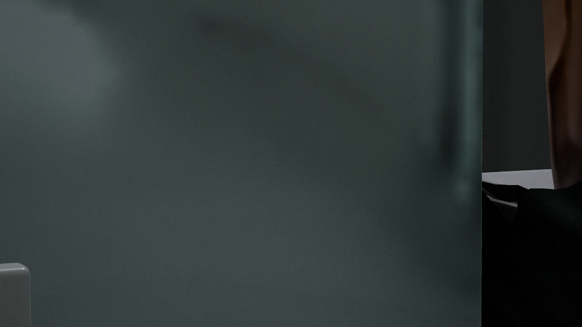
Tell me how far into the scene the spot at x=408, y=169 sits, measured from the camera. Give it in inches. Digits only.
17.6

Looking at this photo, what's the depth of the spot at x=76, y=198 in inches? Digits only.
16.3

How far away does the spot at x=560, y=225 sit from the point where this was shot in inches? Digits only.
18.9

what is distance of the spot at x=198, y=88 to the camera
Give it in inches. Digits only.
16.6

